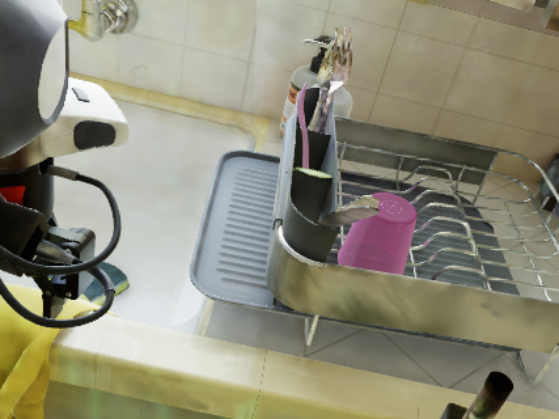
Which lies at the greater depth: the metal utensils @ x=339, y=75 or the dish drying rack @ x=540, y=333?
the metal utensils
Depth-wise, which is further back, pixel x=83, y=287 or pixel x=257, y=62?
pixel x=257, y=62
Is pixel x=469, y=102 more than 200 cm from where the picture was taken?
no
What's the depth of pixel x=355, y=102 in this frame?
approx. 97.2 cm
How far would I have to move to get from the metal utensils @ x=339, y=75 to pixel x=108, y=211 in a straight line?
approx. 48.0 cm
Please determine how far apart the dish drying rack @ x=540, y=333 and pixel x=83, y=287 are.
approx. 43.6 cm
Compared to pixel x=443, y=169, how much farther from the lens is pixel x=108, y=211?
approx. 19.5 cm
